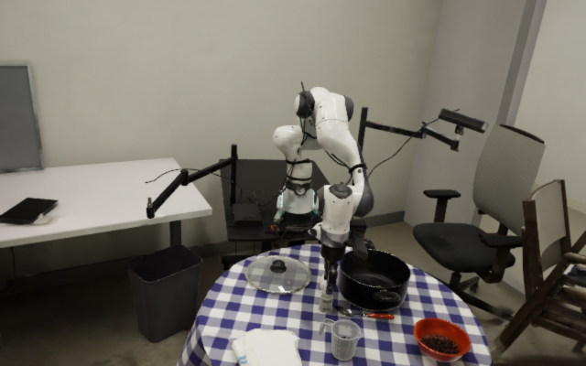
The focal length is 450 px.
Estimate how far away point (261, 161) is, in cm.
278.4
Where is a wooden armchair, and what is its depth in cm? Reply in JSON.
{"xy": [540, 203], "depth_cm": 224.0}
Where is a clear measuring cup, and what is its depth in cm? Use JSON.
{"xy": [343, 345], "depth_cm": 124.8}
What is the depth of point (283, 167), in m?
2.71
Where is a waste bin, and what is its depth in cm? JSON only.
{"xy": [158, 318], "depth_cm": 224.8}
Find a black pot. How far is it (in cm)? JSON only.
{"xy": [382, 298], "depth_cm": 137.8}
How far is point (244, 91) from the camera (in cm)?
279.3
